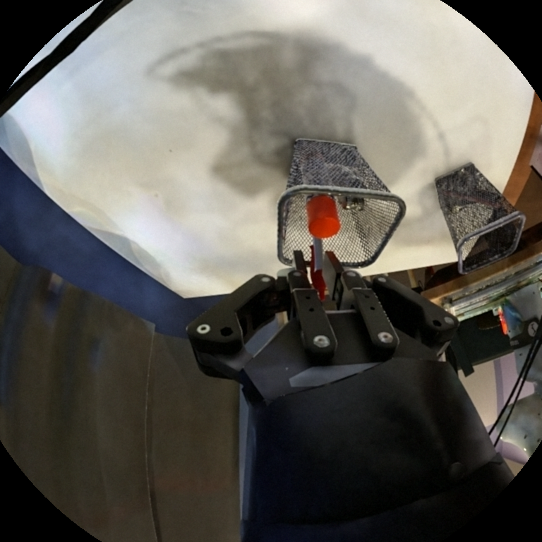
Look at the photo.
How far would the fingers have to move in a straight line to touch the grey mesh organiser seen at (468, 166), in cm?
26.8 centimeters
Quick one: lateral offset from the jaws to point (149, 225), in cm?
left 23.9 centimeters
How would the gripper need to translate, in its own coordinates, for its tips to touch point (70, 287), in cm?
left 31.2 centimeters, then down 4.6 centimeters, then forward 2.0 centimeters
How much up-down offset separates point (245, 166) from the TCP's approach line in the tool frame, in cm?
up 7.4 centimeters
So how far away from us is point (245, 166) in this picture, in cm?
23.6 centimeters
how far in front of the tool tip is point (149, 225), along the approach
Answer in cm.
16.6 centimeters
